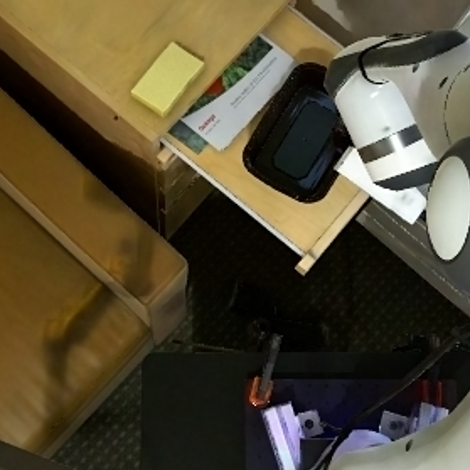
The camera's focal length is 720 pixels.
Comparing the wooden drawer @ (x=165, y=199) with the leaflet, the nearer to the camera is the leaflet.
